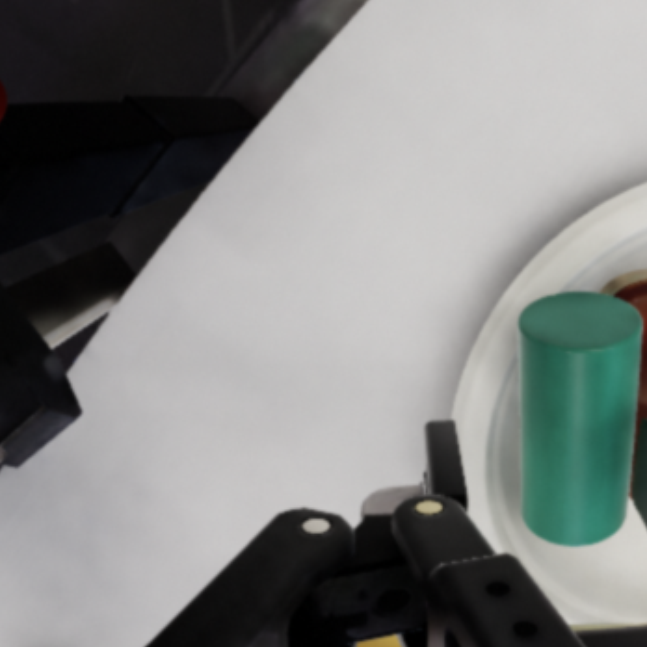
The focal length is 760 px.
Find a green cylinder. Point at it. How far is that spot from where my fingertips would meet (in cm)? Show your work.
Where the fingertips would meet: pixel (544, 454), depth: about 16.9 cm
Green cylinder: pixel (590, 413), depth: about 16.7 cm
Forward = object depth - fingertip depth = 16.7 - 16.9 = -0.2 cm
Right of the fingertips: about 1.0 cm
Down from the fingertips: about -0.9 cm
Distance = sqrt(forward^2 + right^2 + down^2) = sqrt((-0.2)^2 + 1.0^2 + (-0.9)^2) = 1.4 cm
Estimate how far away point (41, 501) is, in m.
0.224
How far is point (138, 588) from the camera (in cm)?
23.0
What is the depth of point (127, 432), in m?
0.216
